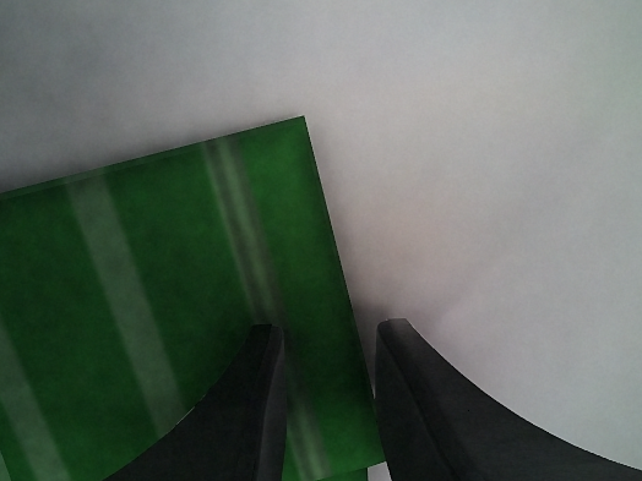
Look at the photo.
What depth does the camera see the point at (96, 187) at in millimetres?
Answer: 111 mm
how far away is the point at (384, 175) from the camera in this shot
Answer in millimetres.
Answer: 125 mm
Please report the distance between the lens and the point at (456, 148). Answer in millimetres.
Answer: 126 mm
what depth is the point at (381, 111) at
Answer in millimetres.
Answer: 122 mm
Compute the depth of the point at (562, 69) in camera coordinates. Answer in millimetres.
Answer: 127 mm
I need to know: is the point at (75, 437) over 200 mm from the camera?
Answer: no
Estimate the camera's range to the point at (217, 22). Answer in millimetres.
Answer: 114 mm
